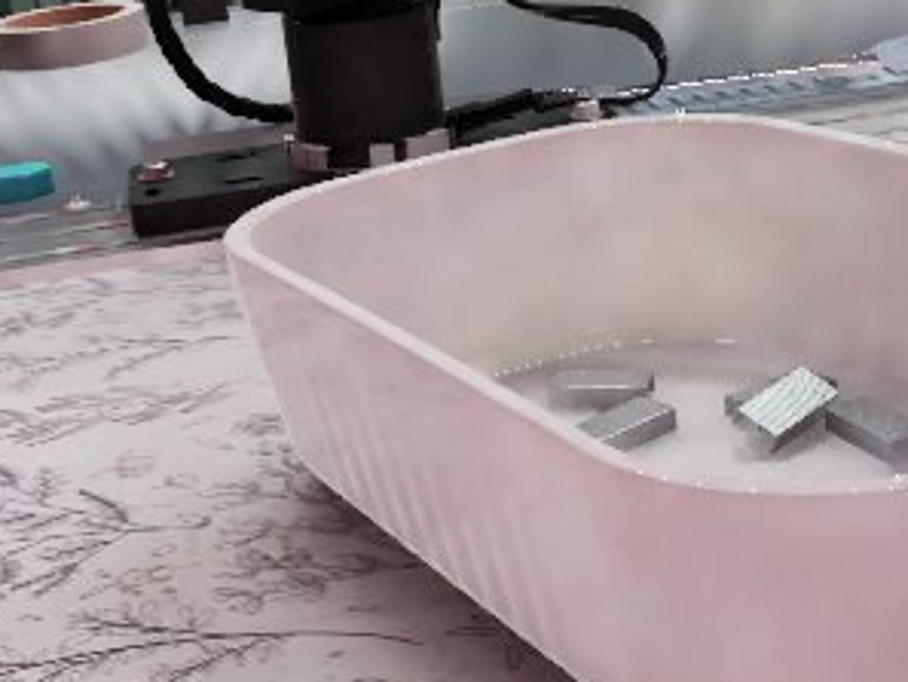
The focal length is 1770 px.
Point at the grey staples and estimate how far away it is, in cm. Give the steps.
Pixel: (600, 383)
Endpoints: (548, 389), (653, 389)
Size in the image = 653 - 548 = 105 px
True size ≈ 3.0 cm
Depth = focal length × true size / size in the image = 1770 × 3.0 / 105 = 50.6 cm
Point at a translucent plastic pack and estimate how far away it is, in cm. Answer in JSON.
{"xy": [906, 50], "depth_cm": 79.1}
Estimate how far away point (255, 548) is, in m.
0.425
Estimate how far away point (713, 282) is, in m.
0.510
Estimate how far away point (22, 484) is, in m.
0.480
